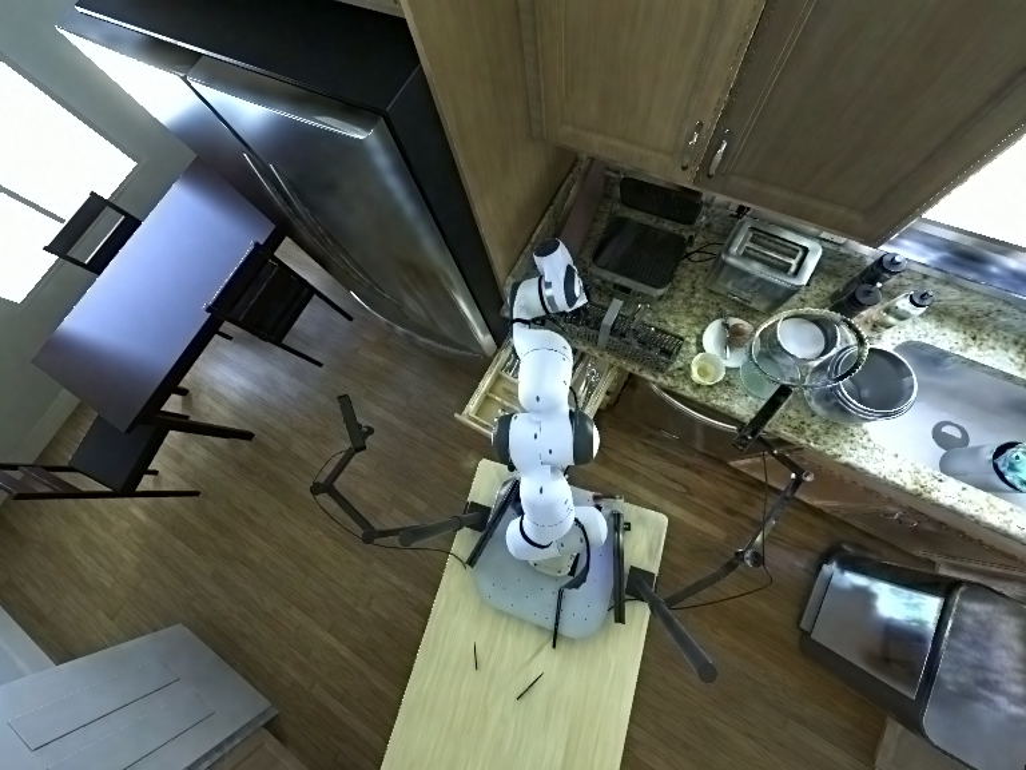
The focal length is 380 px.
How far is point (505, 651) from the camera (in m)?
1.257
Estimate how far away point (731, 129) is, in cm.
78.9
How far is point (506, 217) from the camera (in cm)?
118.4
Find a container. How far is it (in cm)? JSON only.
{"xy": [804, 358], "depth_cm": 111.1}
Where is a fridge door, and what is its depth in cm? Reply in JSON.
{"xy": [314, 170], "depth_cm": 83.1}
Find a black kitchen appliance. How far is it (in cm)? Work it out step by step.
Pixel: (628, 255)
Endpoints: (606, 224), (685, 251)
Apparent size = sqrt((685 - 606)^2 + (251 - 224)^2) = 83 px
Physical size: about 29.4 cm
Depth = focal length * physical size / apparent size = 380 * 29.4 / 83 = 134.6 cm
